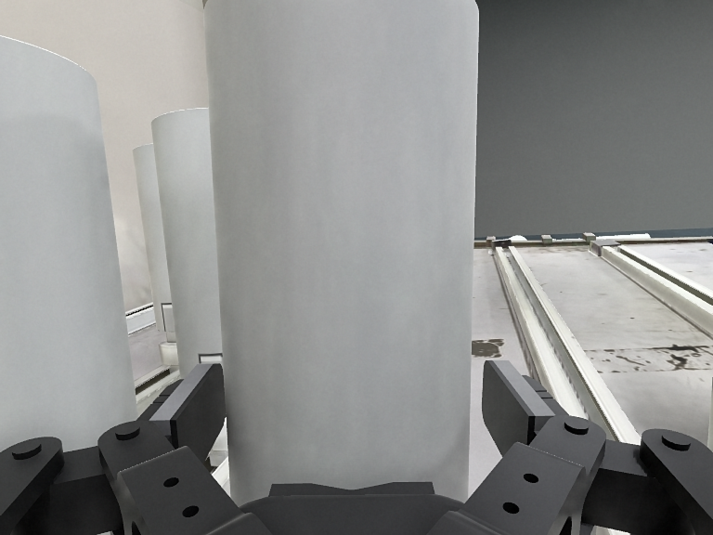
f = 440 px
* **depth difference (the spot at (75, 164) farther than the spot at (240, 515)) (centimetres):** 6.1
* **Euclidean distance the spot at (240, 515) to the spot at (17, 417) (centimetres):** 8.5
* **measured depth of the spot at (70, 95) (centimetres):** 12.8
